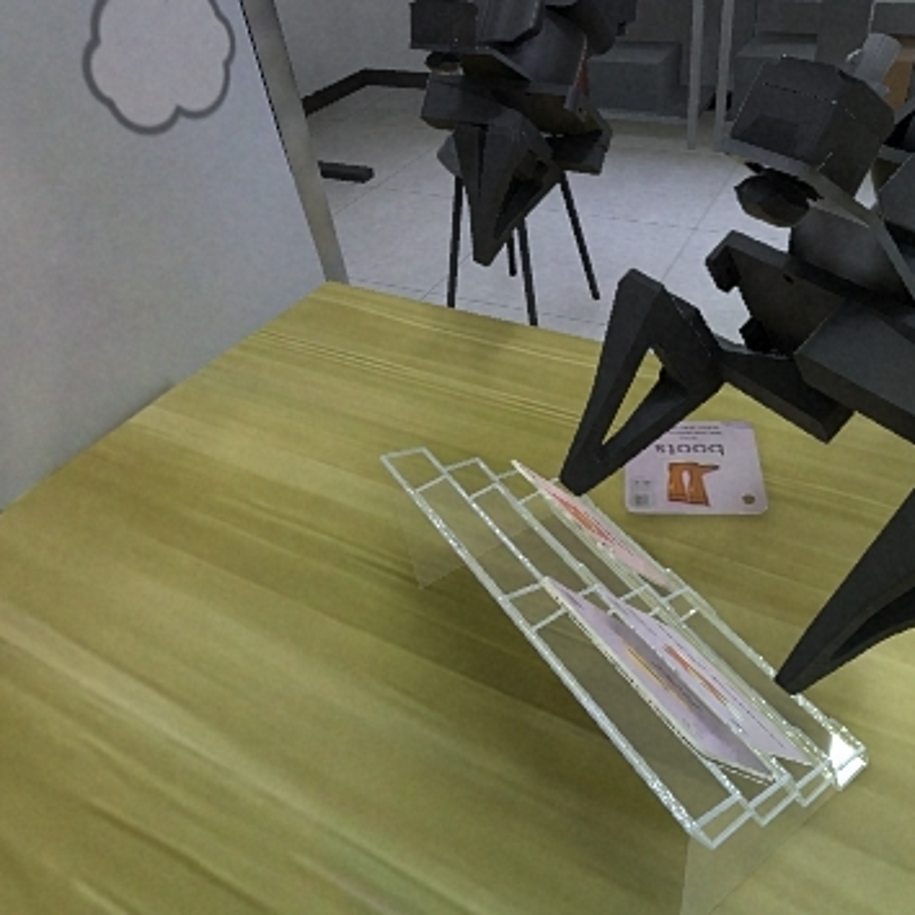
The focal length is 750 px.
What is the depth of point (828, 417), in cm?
25.6
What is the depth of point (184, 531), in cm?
43.3
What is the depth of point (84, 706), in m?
0.350
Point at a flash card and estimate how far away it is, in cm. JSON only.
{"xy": [688, 722], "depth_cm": 22.3}
